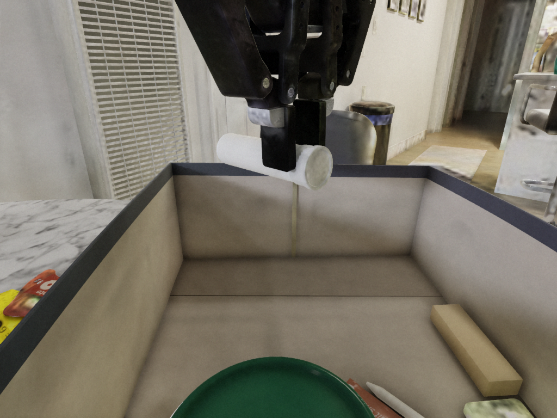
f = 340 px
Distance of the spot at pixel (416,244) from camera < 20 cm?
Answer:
no
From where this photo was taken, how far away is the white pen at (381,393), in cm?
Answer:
22.5
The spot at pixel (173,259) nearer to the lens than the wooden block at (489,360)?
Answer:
no
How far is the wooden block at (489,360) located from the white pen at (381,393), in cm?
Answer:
8.4
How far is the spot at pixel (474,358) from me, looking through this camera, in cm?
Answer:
24.2
